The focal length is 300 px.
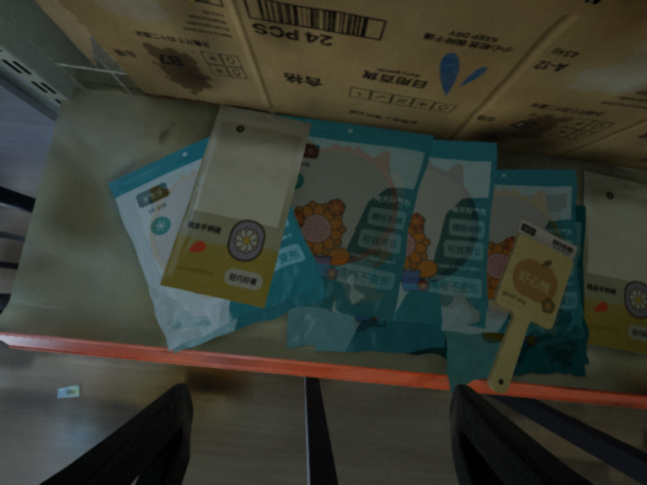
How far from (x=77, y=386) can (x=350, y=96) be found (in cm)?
146.1

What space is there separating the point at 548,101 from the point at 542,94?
1.6cm

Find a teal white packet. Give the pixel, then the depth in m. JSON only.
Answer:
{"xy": [147, 198], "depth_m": 0.350}

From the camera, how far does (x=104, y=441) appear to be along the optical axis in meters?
0.068

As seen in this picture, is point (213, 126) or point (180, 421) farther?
point (213, 126)

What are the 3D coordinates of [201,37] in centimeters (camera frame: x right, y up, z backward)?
(-10.4, 17.5, -25.6)

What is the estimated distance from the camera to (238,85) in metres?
0.330

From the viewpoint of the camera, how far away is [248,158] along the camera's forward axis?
1.174ft

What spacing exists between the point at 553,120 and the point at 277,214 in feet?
1.023

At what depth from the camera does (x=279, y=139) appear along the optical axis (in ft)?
1.192

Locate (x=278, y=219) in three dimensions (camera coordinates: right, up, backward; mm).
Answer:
(-51, 26, -344)

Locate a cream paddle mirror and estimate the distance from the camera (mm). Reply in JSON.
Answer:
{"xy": [549, 270], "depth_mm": 356}

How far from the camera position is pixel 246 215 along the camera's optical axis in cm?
34.3

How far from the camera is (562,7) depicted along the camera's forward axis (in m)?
0.182

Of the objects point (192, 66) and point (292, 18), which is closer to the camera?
point (292, 18)

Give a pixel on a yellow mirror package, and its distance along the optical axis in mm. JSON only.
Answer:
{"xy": [243, 239], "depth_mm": 337}

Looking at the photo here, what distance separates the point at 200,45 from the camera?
26.7cm

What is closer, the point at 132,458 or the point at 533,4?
the point at 132,458

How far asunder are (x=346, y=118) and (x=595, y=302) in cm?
38.9

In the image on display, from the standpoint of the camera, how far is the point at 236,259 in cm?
33.2
